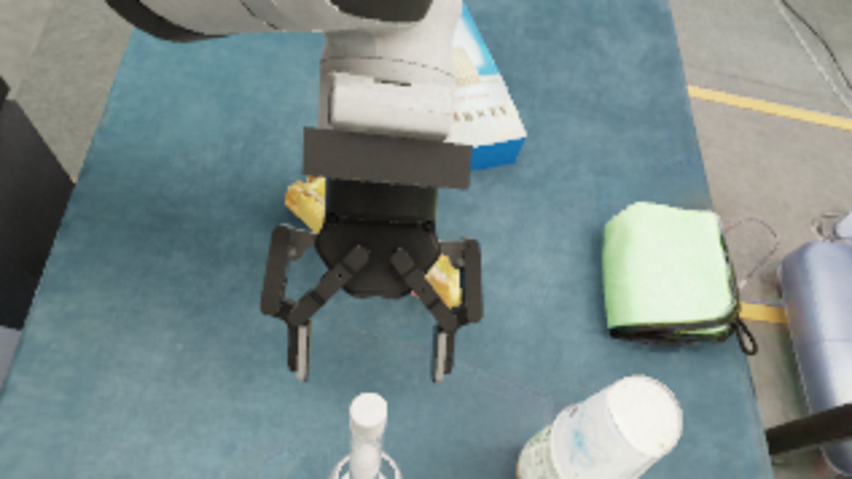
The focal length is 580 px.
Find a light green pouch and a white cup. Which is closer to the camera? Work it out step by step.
Light green pouch: pixel (657, 291), depth ≈ 63.5 cm
White cup: pixel (632, 442), depth ≈ 36.7 cm
Compare the depths: 36.7 < 63.5
Closer: white cup
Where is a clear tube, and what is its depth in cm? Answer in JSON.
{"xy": [358, 469], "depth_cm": 37.4}
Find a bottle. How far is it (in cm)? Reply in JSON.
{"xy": [533, 469], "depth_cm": 47.3}
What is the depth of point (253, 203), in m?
0.605
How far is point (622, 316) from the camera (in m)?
0.626
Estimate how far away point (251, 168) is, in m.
0.622
